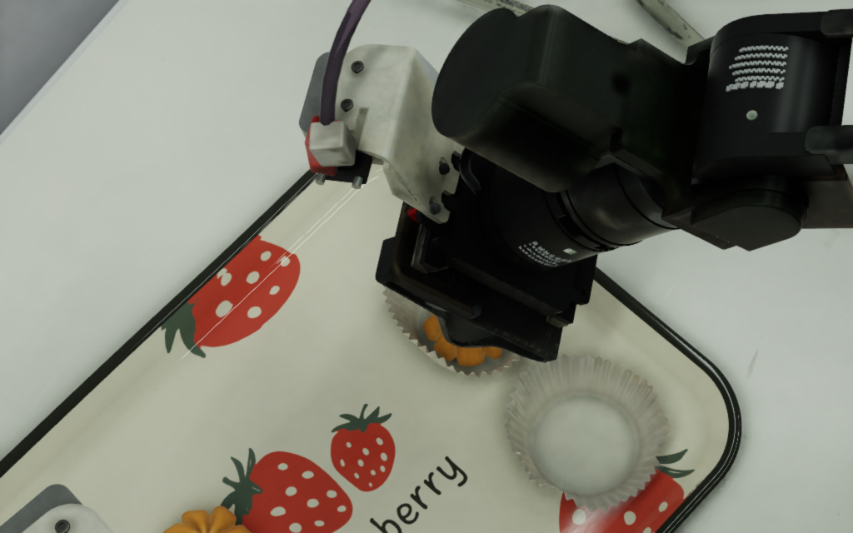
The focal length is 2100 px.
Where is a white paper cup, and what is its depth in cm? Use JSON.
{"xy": [533, 406], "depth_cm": 106.6}
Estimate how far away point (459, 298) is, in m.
0.947
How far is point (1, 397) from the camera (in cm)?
108.2
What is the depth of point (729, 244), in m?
0.852
